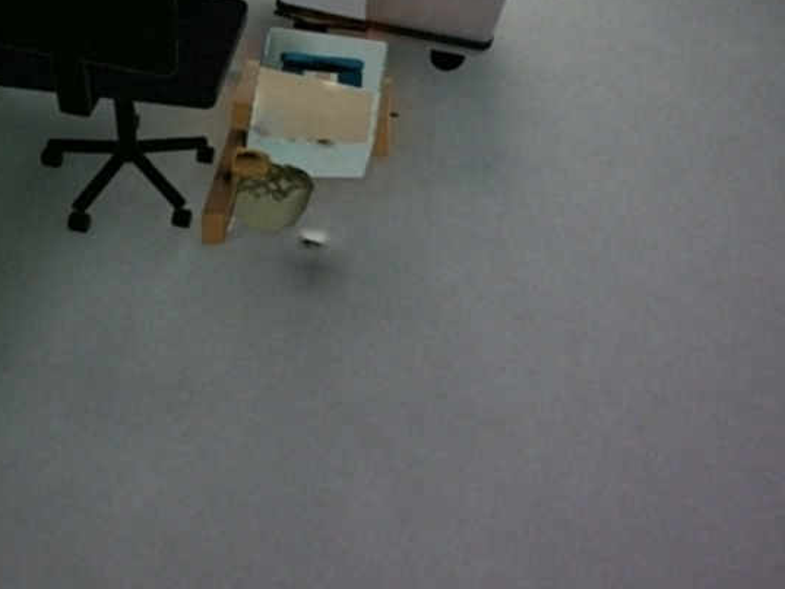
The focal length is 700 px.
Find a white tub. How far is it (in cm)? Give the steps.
Pixel: (336, 119)
Edge pixels: (252, 94), (378, 113)
Span in the image = √((378 − 252)² + (113 − 94)²) = 127 px
Actual span ≈ 33.0 cm
Distance = focal length × actual span ÷ span in the image = 700 × 33.0 ÷ 127 = 181.9 cm
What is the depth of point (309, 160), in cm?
195.4
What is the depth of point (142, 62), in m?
1.277
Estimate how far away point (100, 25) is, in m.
1.232
